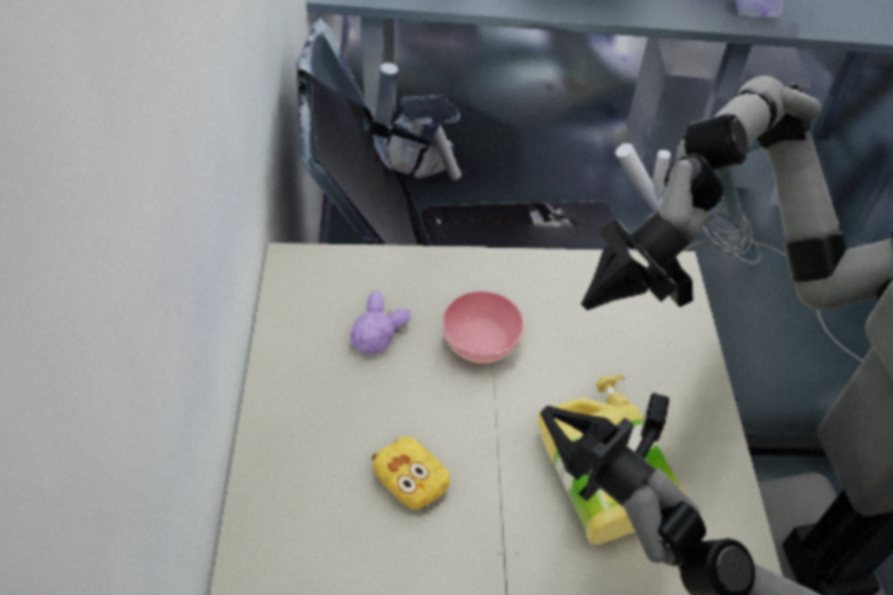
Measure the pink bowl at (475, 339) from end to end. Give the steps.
Physical size: about 13.3 cm
Endpoints: (443, 326), (524, 326)
Size in the image = 524 - 443 = 81 px
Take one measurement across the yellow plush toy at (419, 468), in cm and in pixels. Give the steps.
Physical size: about 7.8 cm
Endpoints: (393, 493), (434, 455)
Size in the image = sqrt((434 - 393)^2 + (493 - 455)^2) = 56 px
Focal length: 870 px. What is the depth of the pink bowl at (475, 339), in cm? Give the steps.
Depth = focal length * physical size / size in the image = 870 * 13.3 / 81 = 142.9 cm
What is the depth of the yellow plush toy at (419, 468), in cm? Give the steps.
Depth = focal length * physical size / size in the image = 870 * 7.8 / 56 = 121.2 cm
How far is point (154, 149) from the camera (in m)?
0.884
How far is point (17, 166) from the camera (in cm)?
58.0
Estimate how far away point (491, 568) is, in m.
1.204
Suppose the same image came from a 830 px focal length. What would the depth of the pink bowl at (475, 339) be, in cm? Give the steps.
Depth = focal length * physical size / size in the image = 830 * 13.3 / 81 = 136.3 cm
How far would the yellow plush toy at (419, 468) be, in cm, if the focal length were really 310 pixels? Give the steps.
Depth = focal length * physical size / size in the image = 310 * 7.8 / 56 = 43.2 cm
